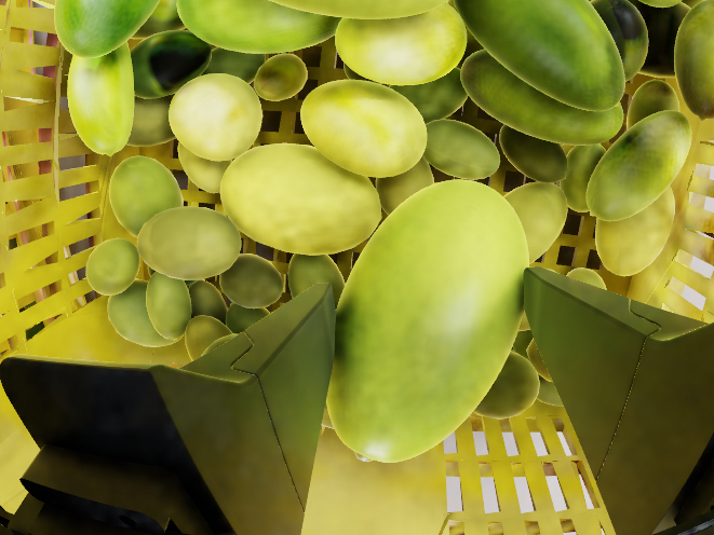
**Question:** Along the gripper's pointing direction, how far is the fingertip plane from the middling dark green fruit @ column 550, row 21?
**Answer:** 2.9 cm

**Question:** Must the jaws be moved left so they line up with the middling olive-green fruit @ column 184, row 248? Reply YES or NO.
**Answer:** YES

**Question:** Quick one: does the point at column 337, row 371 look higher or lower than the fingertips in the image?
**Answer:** lower

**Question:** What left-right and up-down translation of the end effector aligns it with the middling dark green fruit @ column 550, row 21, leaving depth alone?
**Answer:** right by 4.1 cm; up by 7.7 cm

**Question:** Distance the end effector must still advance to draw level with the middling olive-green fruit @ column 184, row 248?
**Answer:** 6.7 cm

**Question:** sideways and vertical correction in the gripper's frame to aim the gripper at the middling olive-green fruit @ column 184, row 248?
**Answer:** left by 10.2 cm; down by 1.3 cm

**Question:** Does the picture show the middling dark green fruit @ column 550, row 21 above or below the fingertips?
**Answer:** above

